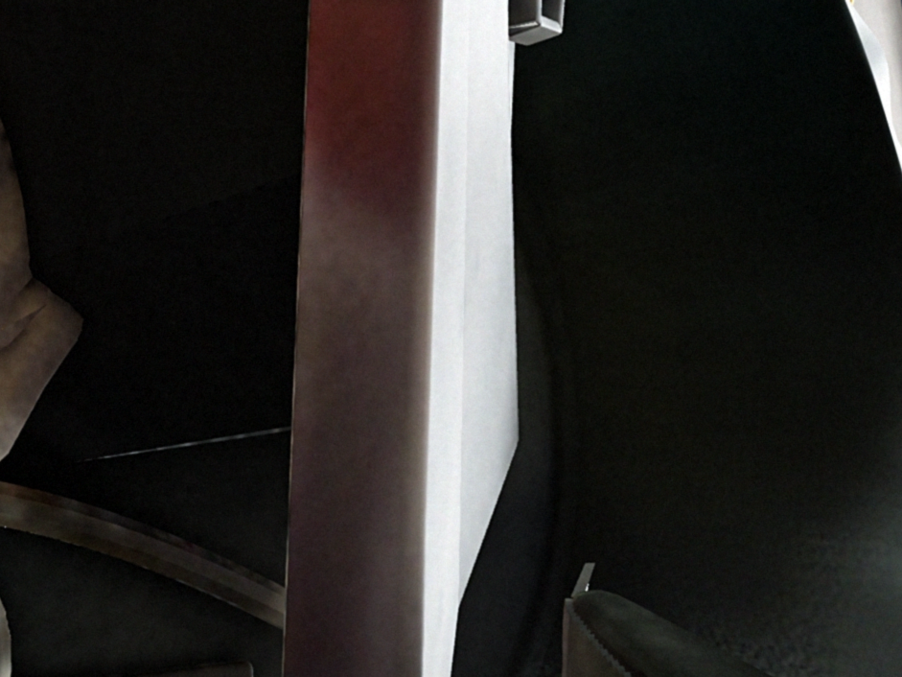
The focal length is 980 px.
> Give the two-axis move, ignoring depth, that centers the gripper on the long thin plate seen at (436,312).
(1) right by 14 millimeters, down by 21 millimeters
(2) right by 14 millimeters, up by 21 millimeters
2
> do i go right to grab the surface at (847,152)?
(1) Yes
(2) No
1
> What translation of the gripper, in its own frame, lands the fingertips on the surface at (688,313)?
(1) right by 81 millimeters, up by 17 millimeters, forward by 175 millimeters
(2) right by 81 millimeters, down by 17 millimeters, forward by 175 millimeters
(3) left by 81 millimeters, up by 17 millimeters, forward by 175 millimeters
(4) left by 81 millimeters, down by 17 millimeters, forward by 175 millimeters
2
